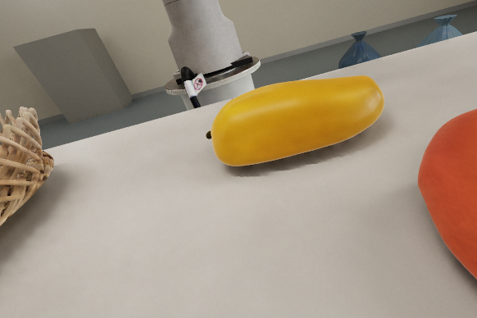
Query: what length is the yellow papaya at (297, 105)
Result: 11.8 cm
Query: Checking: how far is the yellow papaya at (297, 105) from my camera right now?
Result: 13.4 cm
